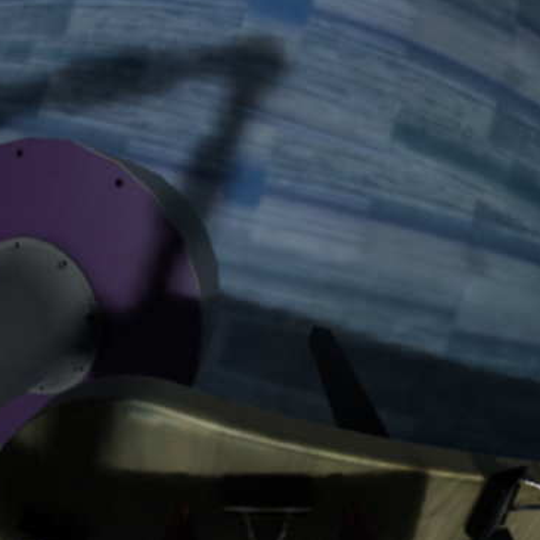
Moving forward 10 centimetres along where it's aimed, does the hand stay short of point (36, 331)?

Yes

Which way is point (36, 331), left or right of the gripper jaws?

Left

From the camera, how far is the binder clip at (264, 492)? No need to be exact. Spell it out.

Fourteen centimetres

